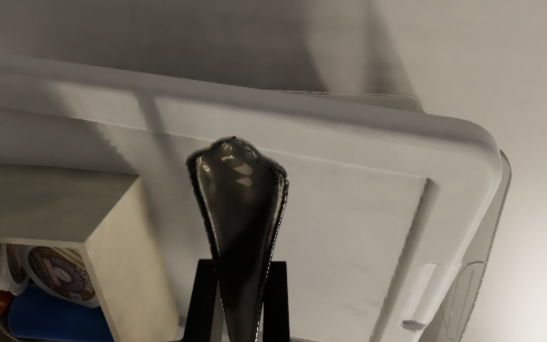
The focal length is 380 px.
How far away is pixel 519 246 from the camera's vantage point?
0.32 metres

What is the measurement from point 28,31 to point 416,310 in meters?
0.36

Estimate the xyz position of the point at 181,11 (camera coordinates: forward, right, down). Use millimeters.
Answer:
(279, -67, -116)

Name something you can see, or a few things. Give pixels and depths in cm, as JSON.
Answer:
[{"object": "metal spoon", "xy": [250, 205], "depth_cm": 9.7}]

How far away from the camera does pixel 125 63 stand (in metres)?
0.31

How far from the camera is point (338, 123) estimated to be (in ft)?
0.52

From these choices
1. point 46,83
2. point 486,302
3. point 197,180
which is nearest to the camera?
point 197,180

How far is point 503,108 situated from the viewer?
26.4cm

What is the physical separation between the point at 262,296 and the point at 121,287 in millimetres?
111

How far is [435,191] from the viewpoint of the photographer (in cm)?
16.7

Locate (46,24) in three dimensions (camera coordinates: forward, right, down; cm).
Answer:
(30.8, -18.2, -11.8)

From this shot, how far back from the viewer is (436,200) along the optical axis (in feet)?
0.55

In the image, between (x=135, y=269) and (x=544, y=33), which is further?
(x=544, y=33)

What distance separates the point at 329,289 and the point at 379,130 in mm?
115

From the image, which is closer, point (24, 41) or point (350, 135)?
point (350, 135)

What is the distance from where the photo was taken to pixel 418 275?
0.20 meters

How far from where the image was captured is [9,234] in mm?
169

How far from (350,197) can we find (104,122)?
0.415ft
